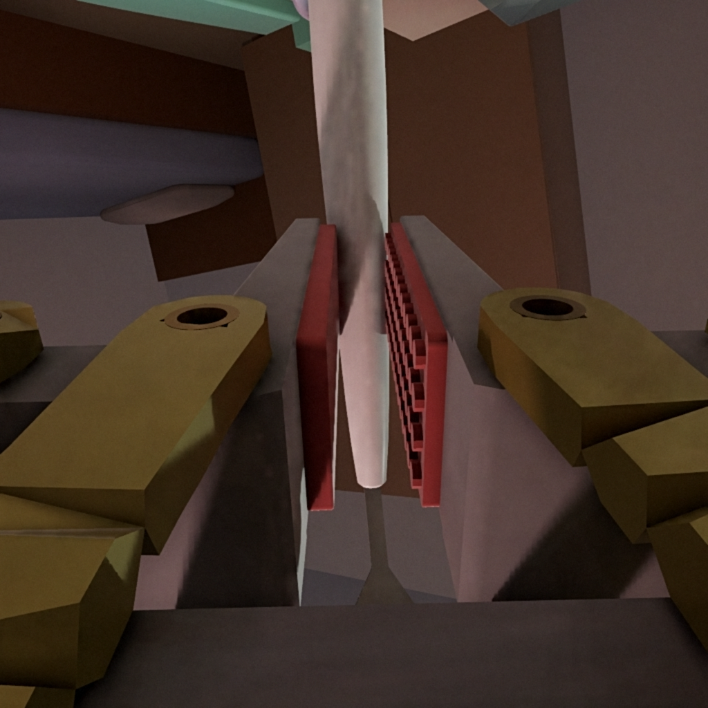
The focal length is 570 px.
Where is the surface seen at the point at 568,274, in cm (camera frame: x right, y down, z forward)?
(71.4, -26.3, 190.6)

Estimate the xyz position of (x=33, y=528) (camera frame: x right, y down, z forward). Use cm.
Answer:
(-1.4, 0.8, 2.5)

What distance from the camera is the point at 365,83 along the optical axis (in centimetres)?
10.3

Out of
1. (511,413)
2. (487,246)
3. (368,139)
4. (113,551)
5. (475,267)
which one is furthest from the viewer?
(487,246)

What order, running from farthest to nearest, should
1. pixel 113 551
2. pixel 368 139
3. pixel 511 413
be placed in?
pixel 368 139, pixel 511 413, pixel 113 551

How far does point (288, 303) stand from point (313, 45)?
66 mm

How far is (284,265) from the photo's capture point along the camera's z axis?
0.255 feet

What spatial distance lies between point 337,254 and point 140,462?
0.085 m

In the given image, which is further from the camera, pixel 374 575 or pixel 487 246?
pixel 487 246

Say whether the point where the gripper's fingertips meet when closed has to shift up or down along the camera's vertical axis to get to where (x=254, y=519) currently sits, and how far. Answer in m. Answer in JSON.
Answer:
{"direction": "down", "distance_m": 0.028}

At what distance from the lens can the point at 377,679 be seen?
0.023 meters

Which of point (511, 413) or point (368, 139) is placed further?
point (368, 139)

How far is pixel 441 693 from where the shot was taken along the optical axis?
0.075 feet

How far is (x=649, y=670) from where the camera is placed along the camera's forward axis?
2.4 centimetres

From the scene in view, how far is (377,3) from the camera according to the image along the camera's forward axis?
0.103 metres

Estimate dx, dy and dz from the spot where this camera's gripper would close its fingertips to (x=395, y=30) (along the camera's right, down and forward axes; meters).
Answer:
(0.034, -0.261, 0.377)

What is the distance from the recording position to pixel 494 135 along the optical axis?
1796mm

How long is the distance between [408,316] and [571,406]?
3.4cm

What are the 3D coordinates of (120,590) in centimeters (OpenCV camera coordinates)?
(-1.0, 1.0, 2.4)

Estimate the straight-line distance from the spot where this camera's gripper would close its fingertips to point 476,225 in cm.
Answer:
187.3

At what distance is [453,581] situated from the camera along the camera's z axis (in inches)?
2.22

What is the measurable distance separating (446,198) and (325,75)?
6.269ft

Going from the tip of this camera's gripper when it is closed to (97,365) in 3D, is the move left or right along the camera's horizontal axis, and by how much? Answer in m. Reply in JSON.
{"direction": "left", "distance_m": 0.019}

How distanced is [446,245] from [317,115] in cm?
4.2

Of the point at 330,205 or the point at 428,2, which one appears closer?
the point at 330,205

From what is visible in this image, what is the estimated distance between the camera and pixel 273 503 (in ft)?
0.158

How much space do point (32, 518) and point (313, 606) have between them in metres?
0.013
